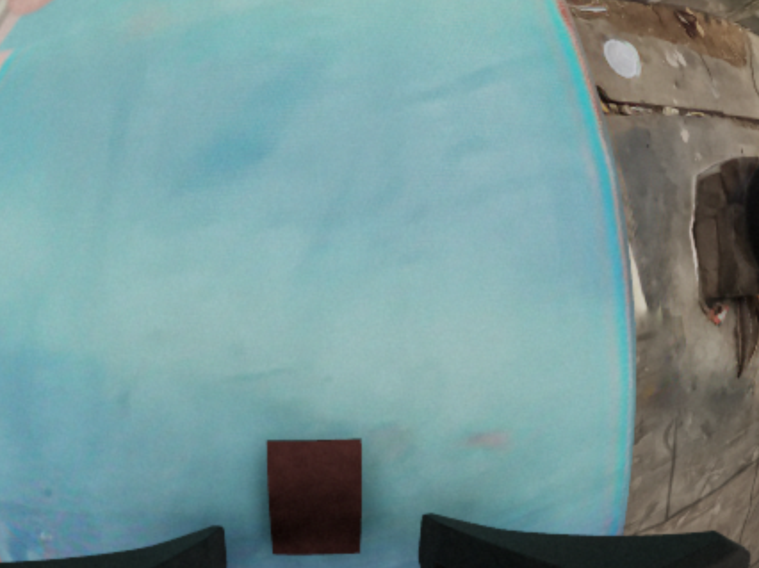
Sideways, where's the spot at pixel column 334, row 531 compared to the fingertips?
right: 3 millimetres
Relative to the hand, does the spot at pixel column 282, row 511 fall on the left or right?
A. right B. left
B.
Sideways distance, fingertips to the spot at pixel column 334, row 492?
right: 3 millimetres
